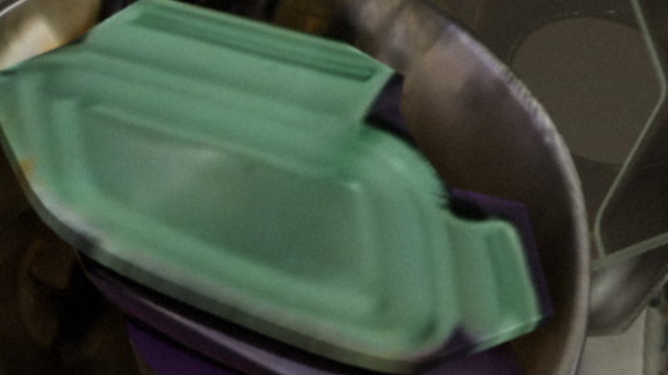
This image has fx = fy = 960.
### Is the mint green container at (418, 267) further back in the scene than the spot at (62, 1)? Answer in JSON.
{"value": false}

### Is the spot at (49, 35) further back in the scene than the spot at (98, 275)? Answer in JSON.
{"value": true}

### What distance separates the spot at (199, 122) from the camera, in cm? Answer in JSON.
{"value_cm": 33}

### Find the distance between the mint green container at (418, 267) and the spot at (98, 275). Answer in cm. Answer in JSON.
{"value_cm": 10}

